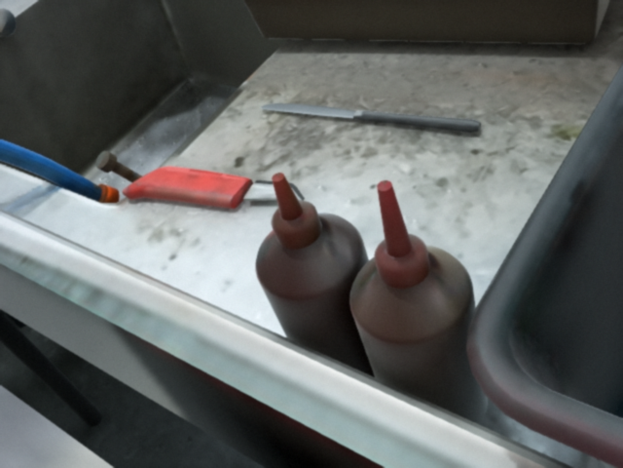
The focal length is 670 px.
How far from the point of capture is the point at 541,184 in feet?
1.700

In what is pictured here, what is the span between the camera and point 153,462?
1.466 metres

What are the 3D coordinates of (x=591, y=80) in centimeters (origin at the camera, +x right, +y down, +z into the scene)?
(24.4, -13.4, 58.5)

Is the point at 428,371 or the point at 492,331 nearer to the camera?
the point at 492,331

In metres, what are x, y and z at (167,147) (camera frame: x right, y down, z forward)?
(-0.255, -0.153, 1.188)

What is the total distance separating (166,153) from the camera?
117.7 cm

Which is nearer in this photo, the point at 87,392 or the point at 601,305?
the point at 601,305

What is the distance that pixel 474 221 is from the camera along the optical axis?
20.07 inches

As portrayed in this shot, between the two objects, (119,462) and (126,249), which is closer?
(126,249)

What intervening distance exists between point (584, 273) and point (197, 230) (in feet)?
1.116

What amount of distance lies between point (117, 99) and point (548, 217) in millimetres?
1002

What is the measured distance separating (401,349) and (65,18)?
0.946m

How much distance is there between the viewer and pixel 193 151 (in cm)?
66.0

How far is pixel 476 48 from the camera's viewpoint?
658 millimetres

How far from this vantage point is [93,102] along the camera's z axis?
1147 mm

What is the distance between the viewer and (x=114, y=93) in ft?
3.855

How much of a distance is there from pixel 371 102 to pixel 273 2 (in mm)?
174
